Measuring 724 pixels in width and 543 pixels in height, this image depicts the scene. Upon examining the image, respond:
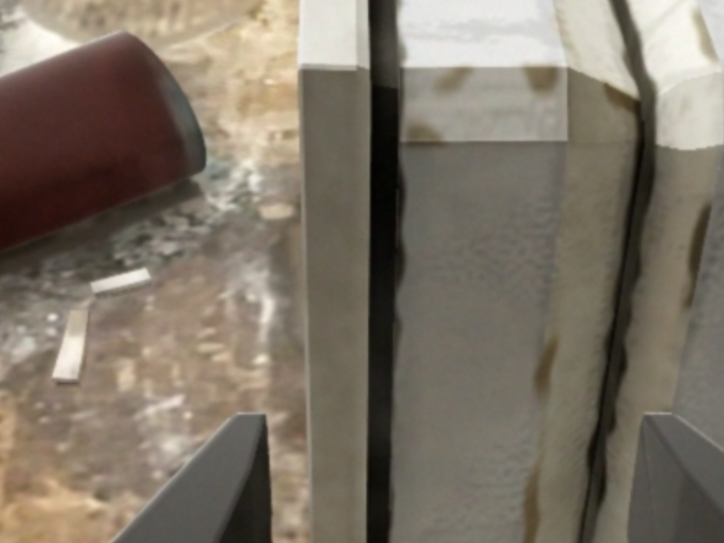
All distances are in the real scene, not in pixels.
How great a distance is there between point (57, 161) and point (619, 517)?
0.156 meters

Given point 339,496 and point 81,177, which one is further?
point 81,177

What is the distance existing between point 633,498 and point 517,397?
61 mm

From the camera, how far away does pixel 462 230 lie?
172 millimetres

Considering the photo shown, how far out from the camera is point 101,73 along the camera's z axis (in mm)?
323

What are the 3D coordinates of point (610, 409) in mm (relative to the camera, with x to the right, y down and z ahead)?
(36, 20, 203)

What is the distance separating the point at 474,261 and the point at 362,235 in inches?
0.69

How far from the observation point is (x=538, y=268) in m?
0.175

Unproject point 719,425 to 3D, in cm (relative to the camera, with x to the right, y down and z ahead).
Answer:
(5.0, 2.1, 19.5)

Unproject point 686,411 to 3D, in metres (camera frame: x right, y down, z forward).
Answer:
(0.044, 0.019, 0.193)

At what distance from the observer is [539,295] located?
0.583 feet

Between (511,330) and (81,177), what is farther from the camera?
(81,177)

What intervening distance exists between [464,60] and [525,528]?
74mm

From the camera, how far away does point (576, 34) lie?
17.5cm

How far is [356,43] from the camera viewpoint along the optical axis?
154 millimetres

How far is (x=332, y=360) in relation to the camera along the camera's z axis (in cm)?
17.4

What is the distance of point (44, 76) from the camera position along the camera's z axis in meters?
0.323

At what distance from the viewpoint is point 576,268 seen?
17.9 centimetres

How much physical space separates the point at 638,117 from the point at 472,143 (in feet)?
0.076
